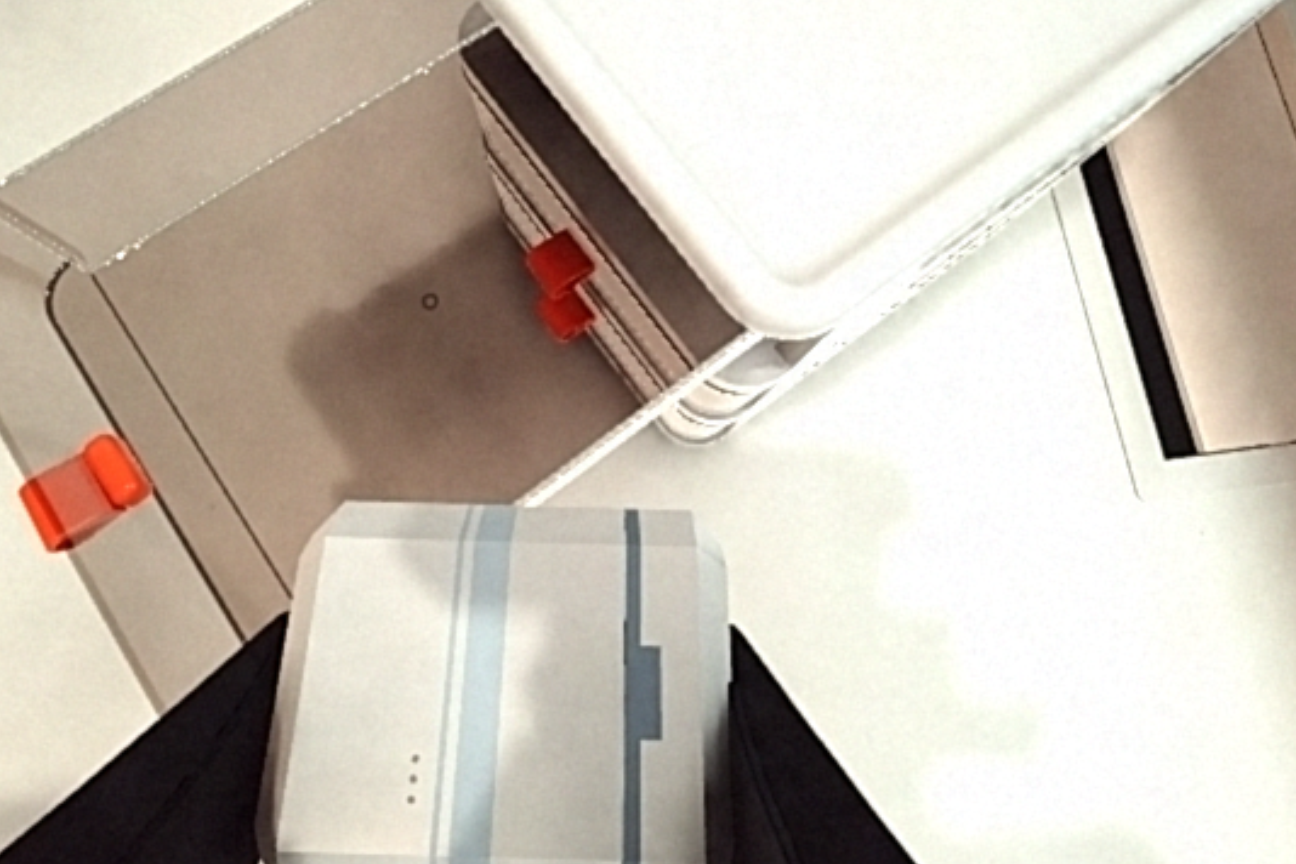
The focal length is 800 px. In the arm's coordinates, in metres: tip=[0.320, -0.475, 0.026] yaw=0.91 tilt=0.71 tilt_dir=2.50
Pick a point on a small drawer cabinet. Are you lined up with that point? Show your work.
Small drawer cabinet: at (860, 25)
Going straight down, the gripper lands at: (519, 654)
Error right in the picture ≈ 0.062 m
Error up in the picture ≈ 0.123 m
Picture right, in the arm's axes = (cos(yaw), sin(yaw)) = (cos(0.91), sin(0.91)) = (0.614, 0.790)
Picture up, in the arm's axes = (-sin(yaw), cos(yaw)) = (-0.790, 0.614)
Move = error right * picture right + error up * picture up = 0.062 * (0.614, 0.790) + 0.123 * (-0.790, 0.614) = (-0.059, 0.125) m
Goal = tip + move = (0.320, -0.475) + (-0.059, 0.125) = (0.261, -0.350) m
Distance to move = sqrt((-0.059)^2 + 0.125^2) = 0.138 m
Lined up (within 0.02 m)? 0.138 >= 0.02, so no
